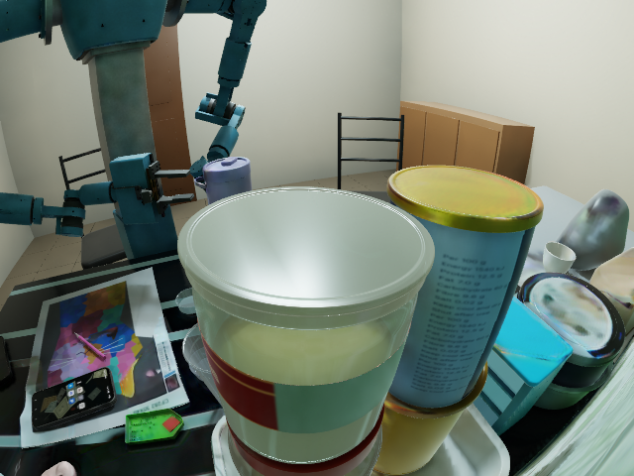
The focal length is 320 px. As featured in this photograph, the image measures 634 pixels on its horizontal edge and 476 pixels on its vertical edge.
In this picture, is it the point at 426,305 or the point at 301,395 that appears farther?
the point at 426,305

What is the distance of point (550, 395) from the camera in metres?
0.322

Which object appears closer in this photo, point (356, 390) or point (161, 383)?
point (356, 390)

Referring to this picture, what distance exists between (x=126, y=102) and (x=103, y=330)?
1.670ft

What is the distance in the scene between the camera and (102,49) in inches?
19.90

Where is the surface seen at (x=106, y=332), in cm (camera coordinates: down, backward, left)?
(18.0, -49.8, 40.0)

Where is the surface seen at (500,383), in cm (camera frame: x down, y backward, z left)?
(16.2, -29.0, -20.5)

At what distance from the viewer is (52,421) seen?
0.305 meters

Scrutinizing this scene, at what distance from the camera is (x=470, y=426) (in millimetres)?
306

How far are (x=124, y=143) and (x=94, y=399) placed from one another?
0.564 m

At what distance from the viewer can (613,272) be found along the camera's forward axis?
425 millimetres

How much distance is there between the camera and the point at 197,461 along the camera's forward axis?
31.4 centimetres

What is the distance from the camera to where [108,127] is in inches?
23.67

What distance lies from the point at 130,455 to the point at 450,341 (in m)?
0.417

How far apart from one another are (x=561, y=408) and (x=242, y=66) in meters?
1.116

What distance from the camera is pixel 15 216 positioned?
462 mm

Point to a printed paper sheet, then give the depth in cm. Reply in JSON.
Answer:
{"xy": [60, 357], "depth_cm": 42.8}

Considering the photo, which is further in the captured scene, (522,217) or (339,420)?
(522,217)
